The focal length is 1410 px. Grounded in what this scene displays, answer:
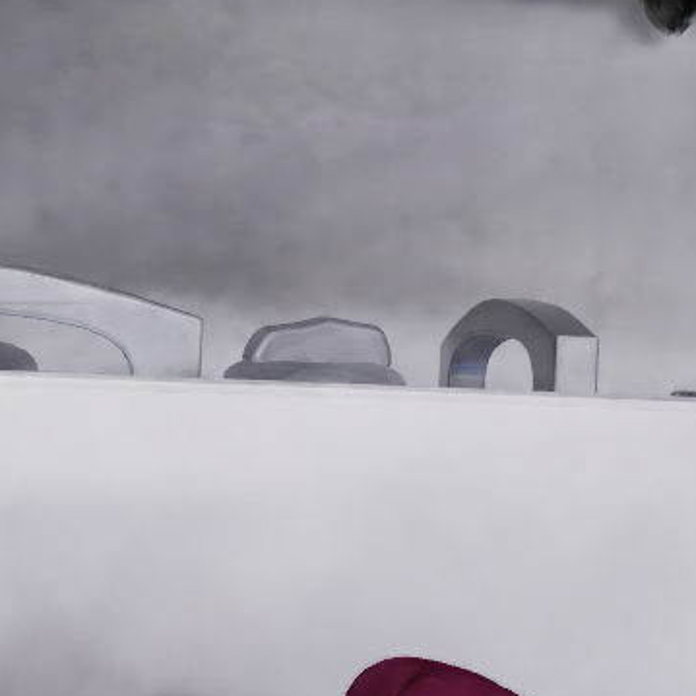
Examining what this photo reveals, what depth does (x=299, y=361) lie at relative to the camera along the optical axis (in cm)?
28.5

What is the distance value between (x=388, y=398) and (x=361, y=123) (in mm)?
456

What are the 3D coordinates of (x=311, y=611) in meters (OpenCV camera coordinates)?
(-0.006, 0.044, 0.236)

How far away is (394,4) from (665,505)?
18.80 inches

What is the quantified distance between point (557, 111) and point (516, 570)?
0.487 meters

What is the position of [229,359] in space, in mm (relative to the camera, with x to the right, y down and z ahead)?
(-56, 6, 668)

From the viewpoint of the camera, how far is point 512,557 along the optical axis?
0.243 meters

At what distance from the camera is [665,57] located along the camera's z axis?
70.8 cm

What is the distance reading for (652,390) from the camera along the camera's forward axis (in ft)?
2.318

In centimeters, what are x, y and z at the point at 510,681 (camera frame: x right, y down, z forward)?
(2.8, 5.7, 24.3)

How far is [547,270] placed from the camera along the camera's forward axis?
2.286ft

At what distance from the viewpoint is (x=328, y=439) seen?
0.778ft

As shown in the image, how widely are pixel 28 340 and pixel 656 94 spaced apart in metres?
0.333

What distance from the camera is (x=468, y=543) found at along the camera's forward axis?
242mm

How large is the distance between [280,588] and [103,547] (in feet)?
0.099

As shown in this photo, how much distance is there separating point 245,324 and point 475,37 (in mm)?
182

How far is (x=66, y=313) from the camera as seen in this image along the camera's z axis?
0.340 m

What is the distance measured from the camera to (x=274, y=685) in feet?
0.772
